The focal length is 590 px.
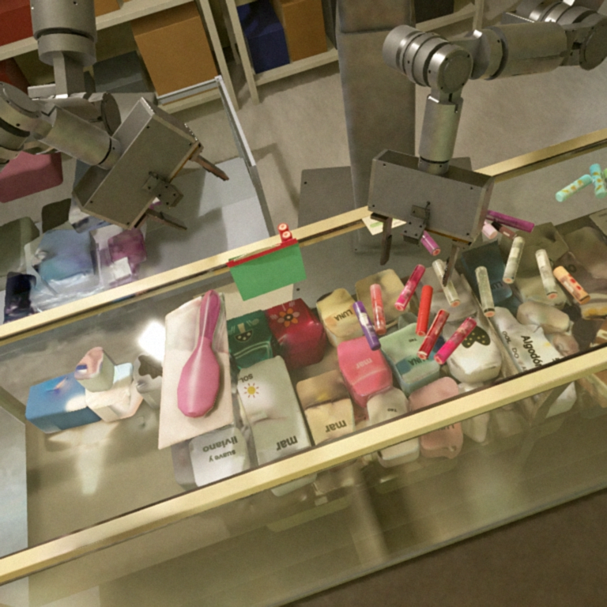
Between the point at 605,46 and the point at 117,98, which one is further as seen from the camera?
the point at 117,98

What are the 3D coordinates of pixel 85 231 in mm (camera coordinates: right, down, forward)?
(-657, -218, 1787)

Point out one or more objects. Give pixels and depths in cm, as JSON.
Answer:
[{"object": "pink lip gloss tube", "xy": [455, 341], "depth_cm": 86.8}, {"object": "hairbrush", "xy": [182, 393], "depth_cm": 87.7}, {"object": "purple gloss tube", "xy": [371, 334], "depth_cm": 89.5}]

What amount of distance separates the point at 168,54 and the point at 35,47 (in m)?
0.51

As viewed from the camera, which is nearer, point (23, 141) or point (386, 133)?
point (23, 141)

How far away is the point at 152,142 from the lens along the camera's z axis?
766 mm

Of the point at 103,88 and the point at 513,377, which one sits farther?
the point at 103,88

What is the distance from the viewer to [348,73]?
1186 millimetres

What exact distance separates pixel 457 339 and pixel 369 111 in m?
0.61

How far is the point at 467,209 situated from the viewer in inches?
31.57

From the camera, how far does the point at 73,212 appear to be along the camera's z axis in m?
1.76

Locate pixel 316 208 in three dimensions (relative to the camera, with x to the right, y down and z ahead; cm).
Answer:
(3.9, -28.2, 175.3)

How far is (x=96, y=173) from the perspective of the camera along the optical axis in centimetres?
78.1

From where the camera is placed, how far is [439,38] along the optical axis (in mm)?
747

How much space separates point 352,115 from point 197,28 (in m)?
1.48

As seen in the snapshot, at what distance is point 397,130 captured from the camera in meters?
1.30

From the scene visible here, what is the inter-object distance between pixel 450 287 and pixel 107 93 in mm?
630

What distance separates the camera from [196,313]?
98.3 centimetres
